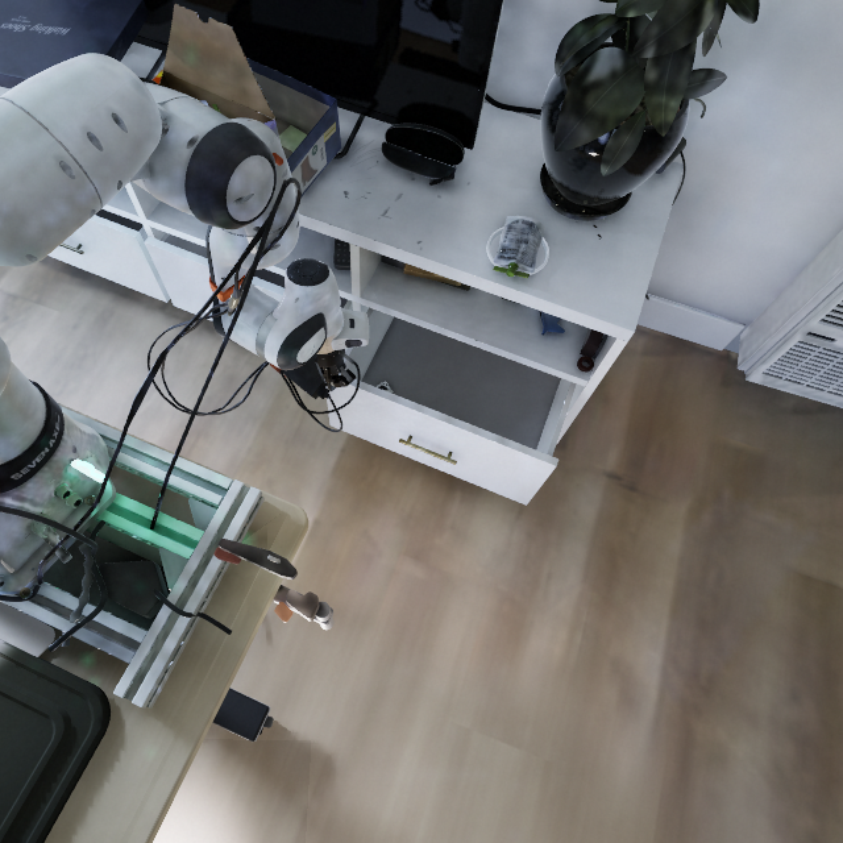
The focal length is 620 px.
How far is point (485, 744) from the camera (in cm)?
133.3
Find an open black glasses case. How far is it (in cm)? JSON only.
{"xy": [410, 152], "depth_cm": 119.1}
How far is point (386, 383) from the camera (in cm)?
155.3
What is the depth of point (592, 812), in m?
1.286
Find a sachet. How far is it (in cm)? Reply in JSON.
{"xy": [516, 236], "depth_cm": 114.7}
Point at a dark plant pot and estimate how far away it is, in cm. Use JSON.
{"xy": [627, 99], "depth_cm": 89.8}
